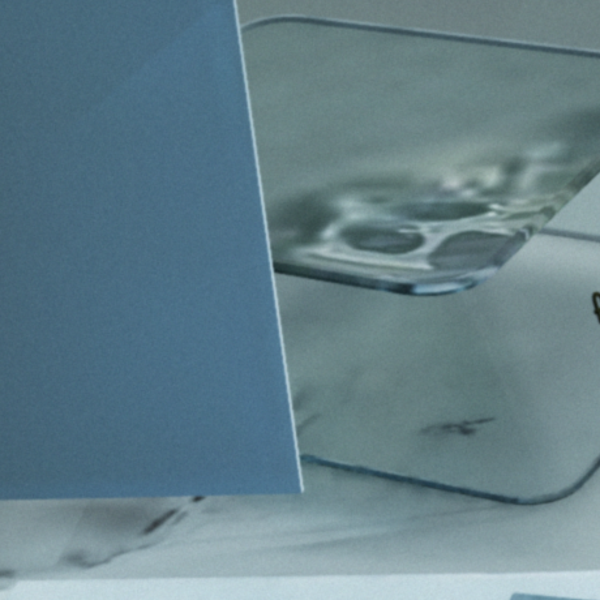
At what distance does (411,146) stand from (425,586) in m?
0.16

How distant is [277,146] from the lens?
3.513ft

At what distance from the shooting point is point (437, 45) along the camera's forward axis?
1.13m

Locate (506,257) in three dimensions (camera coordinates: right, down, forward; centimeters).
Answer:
(6.2, -1.3, 98.2)

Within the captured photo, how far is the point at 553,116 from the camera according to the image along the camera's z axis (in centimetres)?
106.7

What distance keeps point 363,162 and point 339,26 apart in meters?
0.12

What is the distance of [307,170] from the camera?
1052mm

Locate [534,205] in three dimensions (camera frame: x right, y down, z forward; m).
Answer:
(0.072, -0.029, 1.011)

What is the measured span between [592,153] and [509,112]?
1.76 inches

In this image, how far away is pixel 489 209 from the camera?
101.2cm

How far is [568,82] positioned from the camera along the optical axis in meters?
1.09

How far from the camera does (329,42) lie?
1144 millimetres

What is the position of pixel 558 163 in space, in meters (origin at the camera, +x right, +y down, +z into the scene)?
(0.082, -0.043, 1.035)

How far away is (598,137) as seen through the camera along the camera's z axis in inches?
41.32

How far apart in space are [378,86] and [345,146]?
47 millimetres

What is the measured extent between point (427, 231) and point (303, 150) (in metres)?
0.08

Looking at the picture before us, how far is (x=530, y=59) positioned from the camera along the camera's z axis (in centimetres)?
111.1
